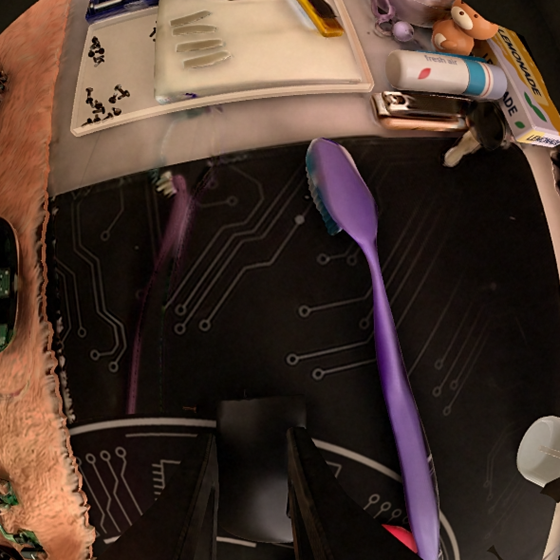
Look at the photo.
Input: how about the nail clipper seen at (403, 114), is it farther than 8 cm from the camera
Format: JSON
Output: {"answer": true}
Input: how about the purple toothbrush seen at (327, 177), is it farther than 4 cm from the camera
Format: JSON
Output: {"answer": true}
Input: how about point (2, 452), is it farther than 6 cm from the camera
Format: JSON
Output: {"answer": true}
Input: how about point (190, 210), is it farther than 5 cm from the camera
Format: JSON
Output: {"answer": true}
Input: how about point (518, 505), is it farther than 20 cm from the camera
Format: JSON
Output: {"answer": false}
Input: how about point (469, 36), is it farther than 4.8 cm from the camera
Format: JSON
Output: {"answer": true}
